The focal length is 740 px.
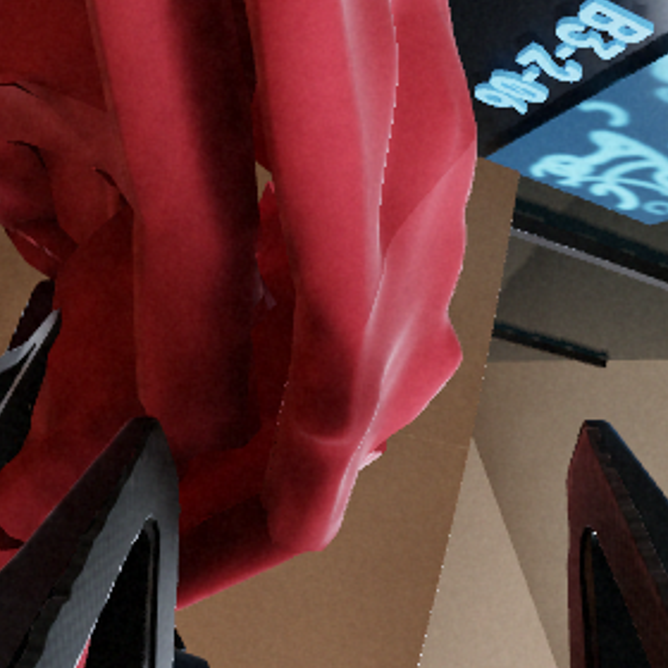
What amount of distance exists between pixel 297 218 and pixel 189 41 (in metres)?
0.02

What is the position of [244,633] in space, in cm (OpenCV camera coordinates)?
(-12.8, 41.2, 95.7)

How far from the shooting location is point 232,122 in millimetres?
74

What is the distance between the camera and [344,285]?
67 mm

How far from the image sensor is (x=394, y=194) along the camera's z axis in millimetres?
83

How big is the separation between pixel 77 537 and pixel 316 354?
0.03 metres

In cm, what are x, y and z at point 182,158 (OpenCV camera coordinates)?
(-1.6, -1.8, 7.3)

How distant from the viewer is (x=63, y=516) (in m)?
0.07

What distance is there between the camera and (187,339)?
9.3 centimetres

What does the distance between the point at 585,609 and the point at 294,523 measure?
4.1 centimetres

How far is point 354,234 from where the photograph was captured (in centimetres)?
6.3

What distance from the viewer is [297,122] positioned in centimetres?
5.4

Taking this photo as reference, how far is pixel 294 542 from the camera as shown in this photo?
0.327 ft

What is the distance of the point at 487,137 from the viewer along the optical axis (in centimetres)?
111.7

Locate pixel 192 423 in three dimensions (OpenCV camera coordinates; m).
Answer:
(-0.021, 0.013, 0.106)
